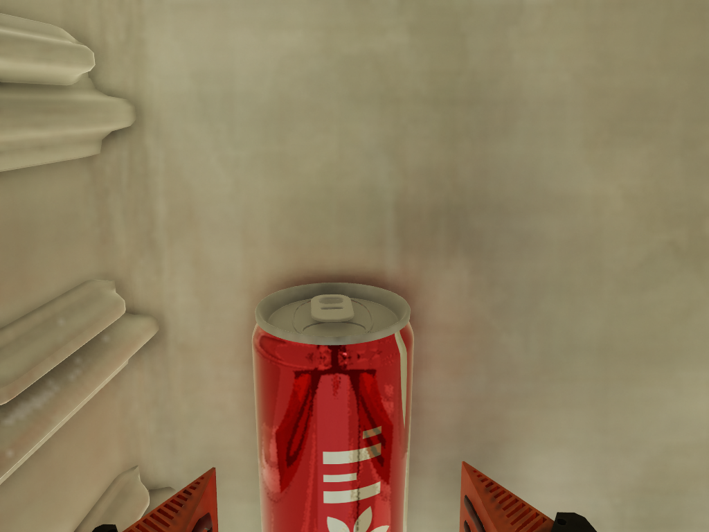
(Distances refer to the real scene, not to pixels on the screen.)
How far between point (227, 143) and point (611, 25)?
0.144m

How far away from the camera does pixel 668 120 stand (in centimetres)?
19.6

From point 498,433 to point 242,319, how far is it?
120mm

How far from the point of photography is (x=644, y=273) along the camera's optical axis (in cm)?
21.2

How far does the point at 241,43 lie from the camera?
0.659 feet

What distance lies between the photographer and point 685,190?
7.97 inches

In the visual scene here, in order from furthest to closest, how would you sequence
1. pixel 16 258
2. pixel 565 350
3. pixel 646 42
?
1. pixel 565 350
2. pixel 646 42
3. pixel 16 258

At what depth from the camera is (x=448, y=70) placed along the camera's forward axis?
0.648 feet

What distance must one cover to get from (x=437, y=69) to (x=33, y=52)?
128mm

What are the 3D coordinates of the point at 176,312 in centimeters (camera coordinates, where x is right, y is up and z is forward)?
(-7.6, -2.0, 23.4)

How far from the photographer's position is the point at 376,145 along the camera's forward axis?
8.15 inches

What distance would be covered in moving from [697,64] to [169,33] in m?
0.188

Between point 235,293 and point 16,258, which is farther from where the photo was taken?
point 235,293

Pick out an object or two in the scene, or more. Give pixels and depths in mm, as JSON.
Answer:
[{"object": "red soda can", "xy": [310, 420], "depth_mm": 169}]

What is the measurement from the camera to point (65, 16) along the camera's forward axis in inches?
7.31

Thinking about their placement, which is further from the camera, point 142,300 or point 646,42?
point 142,300

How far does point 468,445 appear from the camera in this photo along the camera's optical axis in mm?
240

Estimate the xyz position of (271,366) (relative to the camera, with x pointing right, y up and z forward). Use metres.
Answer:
(-0.026, -0.031, 0.171)
